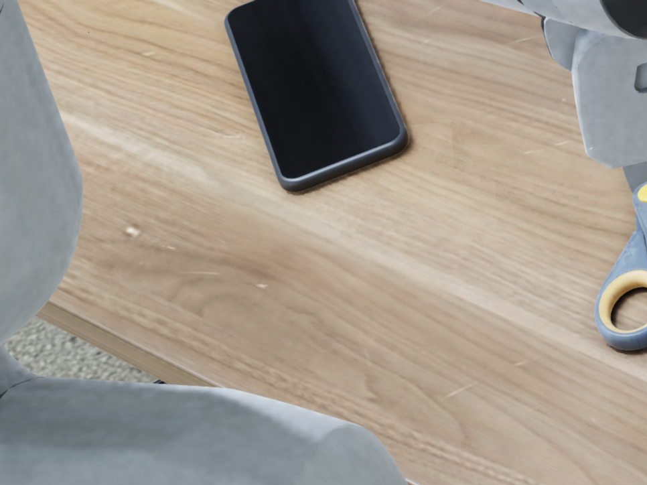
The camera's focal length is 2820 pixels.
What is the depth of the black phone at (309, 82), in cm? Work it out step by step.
Actual size ≈ 7.6 cm
Edge pixels: (251, 105), (377, 57)
Size in the image = √((377 - 251)² + (105 - 57)²) = 135 px
Distance = focal length × actual size / size in the image = 2820 × 7.6 / 135 = 158.8 cm
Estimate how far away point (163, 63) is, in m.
1.662
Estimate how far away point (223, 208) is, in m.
1.552
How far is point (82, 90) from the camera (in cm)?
166.6
